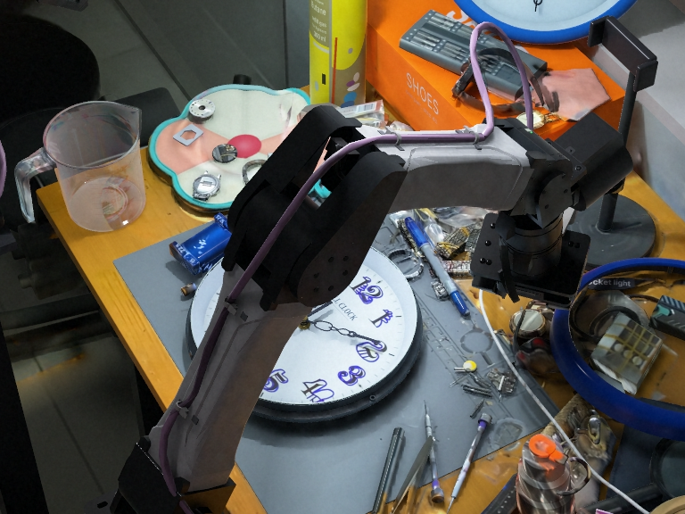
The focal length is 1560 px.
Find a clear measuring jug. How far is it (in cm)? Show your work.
Location: (101, 195)
Edge pixels: (14, 170), (141, 164)
Span in the image = sqrt((141 - 14)^2 + (170 - 164)^2) = 127 px
Actual span: about 13.6 cm
Distance from the camera = focal length * actual span / span in the image = 1560 * 13.6 / 127 = 167.1 cm
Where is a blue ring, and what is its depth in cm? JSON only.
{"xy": [568, 363], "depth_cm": 151.4}
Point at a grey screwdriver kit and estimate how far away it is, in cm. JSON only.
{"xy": [428, 42], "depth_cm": 173.2}
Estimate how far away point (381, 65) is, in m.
1.812
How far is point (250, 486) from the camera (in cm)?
149.4
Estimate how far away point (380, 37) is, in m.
1.772
